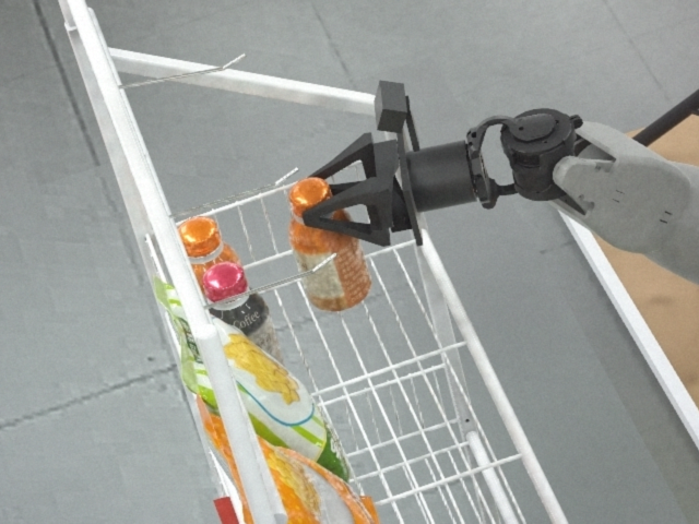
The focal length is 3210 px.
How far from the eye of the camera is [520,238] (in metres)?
4.432

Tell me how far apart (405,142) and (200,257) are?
21.3 cm

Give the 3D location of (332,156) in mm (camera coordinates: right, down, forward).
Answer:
(-25, -153, 4653)

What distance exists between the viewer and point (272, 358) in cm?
278.6

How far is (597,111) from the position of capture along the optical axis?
4.614 metres

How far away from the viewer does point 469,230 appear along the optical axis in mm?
4466

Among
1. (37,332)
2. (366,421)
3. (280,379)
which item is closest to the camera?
(280,379)

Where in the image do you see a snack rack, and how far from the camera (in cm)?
[133, 171], 230.7 cm

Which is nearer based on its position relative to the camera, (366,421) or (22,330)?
(366,421)

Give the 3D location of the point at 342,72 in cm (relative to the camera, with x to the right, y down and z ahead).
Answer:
(-1.1, -28.4, 480.4)

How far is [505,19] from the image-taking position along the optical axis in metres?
4.828

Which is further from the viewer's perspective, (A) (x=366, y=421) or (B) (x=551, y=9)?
(B) (x=551, y=9)

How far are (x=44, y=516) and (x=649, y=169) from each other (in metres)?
1.508

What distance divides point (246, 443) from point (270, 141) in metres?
2.516

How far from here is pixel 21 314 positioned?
4.514 meters

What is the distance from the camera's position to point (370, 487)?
13.495 ft

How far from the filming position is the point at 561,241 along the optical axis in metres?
4.410

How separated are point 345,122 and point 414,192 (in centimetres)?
185.0
